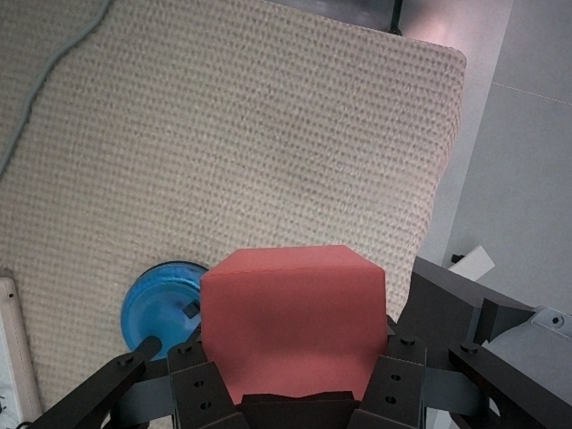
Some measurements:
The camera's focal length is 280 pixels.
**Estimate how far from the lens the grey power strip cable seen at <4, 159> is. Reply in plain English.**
The distance from the camera to the grey power strip cable seen at <4, 159> is 13.7 inches.

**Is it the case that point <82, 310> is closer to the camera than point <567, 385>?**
no

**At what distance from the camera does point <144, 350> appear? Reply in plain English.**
Point <144, 350> appears at a camera distance of 12.4 inches.

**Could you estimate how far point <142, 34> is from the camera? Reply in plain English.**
From the lens, point <142, 34> is about 13.6 inches away.

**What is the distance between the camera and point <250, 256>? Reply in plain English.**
In this image, the depth of point <250, 256> is roughly 5.6 inches.

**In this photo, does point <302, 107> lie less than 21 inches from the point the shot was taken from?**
yes

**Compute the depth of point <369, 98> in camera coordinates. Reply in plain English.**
The distance between the lens and point <369, 98> is 13.7 inches.

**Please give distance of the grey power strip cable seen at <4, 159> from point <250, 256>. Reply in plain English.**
The real-world distance between the grey power strip cable seen at <4, 159> and point <250, 256> is approximately 16.0 inches.

